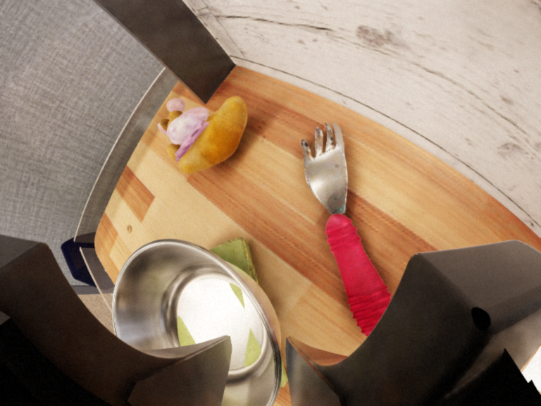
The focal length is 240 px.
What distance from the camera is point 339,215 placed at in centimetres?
12.8

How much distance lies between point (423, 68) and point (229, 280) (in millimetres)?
154

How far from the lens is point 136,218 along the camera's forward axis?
20.3 centimetres

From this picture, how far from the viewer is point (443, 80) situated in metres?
0.07

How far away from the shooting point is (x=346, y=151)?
14.5cm

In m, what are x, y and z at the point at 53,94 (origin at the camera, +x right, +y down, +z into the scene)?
(-0.201, -0.100, 0.143)

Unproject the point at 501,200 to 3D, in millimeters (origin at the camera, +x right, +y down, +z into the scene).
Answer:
(143, -2, 101)

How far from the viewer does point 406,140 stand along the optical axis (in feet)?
0.43

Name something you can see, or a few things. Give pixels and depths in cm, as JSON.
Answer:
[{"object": "lumpy orange-brown toy", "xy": [216, 139], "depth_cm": 15.0}, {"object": "fork", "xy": [358, 272], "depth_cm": 12.1}]

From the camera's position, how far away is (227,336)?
106 mm

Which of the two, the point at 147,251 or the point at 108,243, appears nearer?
the point at 147,251

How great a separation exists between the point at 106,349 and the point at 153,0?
0.17m

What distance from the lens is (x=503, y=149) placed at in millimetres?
71

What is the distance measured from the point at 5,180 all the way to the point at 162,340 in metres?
0.22

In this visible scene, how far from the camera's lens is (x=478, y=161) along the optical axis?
9.3 cm

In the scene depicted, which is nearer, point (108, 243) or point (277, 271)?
point (277, 271)

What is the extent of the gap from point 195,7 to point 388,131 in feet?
0.50

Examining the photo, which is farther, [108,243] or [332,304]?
[108,243]
